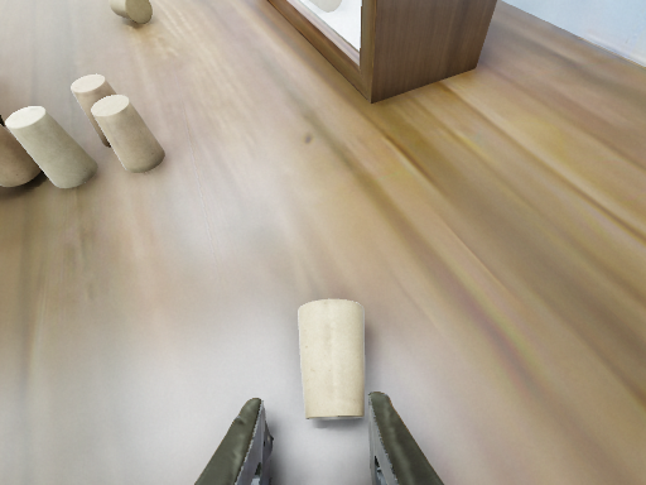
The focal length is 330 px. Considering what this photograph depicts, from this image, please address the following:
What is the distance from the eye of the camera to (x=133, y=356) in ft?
0.37

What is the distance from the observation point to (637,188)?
14.1cm

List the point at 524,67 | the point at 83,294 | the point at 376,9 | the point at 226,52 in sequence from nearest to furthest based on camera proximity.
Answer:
1. the point at 83,294
2. the point at 376,9
3. the point at 524,67
4. the point at 226,52

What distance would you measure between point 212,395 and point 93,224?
0.10 metres

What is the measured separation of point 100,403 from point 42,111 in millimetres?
123

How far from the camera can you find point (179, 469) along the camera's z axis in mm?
93

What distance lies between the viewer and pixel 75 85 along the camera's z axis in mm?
158

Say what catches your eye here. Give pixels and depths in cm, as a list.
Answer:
- tan cork (323,390): 8.7 cm
- pale cork (62,147): 14.9 cm

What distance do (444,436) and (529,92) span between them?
0.601ft

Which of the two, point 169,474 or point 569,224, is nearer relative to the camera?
point 169,474

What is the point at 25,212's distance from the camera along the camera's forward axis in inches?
6.05

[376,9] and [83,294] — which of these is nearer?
[83,294]

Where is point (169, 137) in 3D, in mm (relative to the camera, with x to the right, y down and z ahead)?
(-83, -57, 180)

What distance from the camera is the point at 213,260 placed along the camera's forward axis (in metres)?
0.13

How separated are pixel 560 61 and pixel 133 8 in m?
0.30

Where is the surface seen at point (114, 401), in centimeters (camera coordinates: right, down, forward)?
(-6.5, 5.0, 10.4)

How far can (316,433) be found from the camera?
96 mm

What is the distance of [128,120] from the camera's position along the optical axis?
0.480 ft
